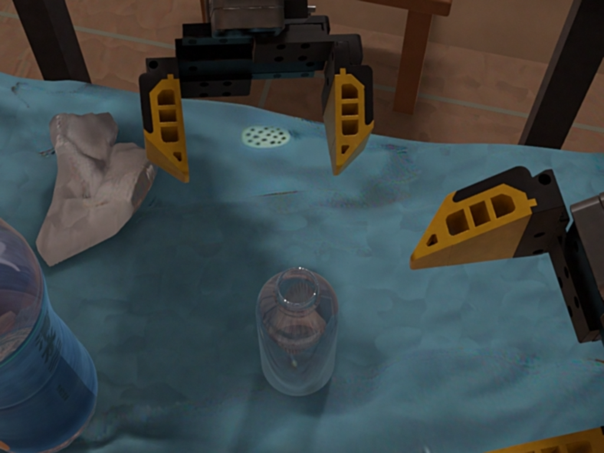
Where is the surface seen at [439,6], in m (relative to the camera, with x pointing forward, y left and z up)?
(1.068, -0.161, 0.257)

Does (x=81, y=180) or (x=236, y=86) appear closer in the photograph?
(x=236, y=86)

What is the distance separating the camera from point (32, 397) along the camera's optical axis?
20.92 inches

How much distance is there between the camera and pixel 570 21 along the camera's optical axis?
910mm

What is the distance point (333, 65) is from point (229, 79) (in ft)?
0.253

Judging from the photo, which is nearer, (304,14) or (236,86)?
(304,14)

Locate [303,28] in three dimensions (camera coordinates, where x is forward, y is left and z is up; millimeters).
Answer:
(597, -1, 130)

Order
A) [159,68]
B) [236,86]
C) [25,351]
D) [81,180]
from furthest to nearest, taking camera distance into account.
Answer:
[81,180], [236,86], [159,68], [25,351]

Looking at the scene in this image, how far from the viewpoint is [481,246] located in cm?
44.9

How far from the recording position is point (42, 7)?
42.16 inches

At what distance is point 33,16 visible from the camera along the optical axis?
3.572 feet

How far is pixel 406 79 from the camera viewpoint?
123.1cm

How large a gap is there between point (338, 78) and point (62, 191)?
0.230 meters

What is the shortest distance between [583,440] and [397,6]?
0.781 metres

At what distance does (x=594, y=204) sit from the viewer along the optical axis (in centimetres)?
35.5

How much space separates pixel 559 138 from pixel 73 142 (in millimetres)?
600

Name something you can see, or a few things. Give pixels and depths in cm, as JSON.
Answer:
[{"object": "small clear plastic bottle", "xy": [289, 346], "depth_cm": 55.4}, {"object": "brown wooden furniture", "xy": [417, 43], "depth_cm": 116.3}]

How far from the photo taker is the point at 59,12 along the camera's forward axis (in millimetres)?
1107
